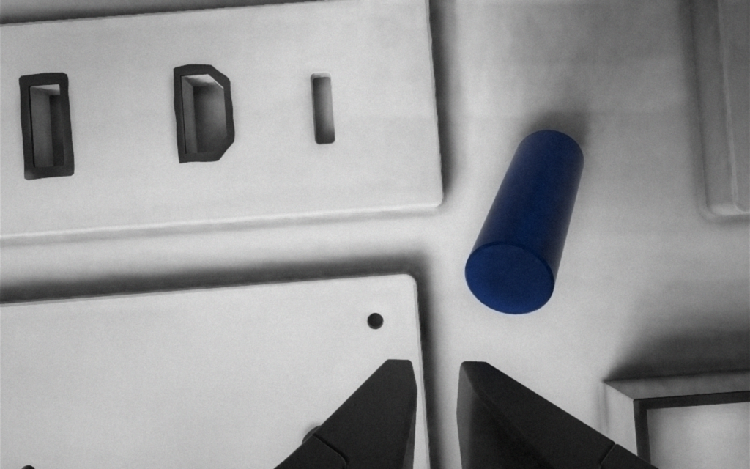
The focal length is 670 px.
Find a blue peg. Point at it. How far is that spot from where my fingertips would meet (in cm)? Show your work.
Where the fingertips would meet: pixel (433, 392), depth ≈ 10.9 cm
Blue peg: pixel (539, 218), depth ≈ 12.4 cm
Forward = object depth - fingertip depth = 12.4 - 10.9 = 1.5 cm
Right of the fingertips ≈ 2.1 cm
Down from the fingertips ≈ -2.9 cm
Straight-line distance = √(forward² + right² + down²) = √(1.5² + 2.1² + (-2.9)²) = 3.9 cm
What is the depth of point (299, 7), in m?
0.157
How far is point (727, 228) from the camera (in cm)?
16.4
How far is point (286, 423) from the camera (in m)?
0.155
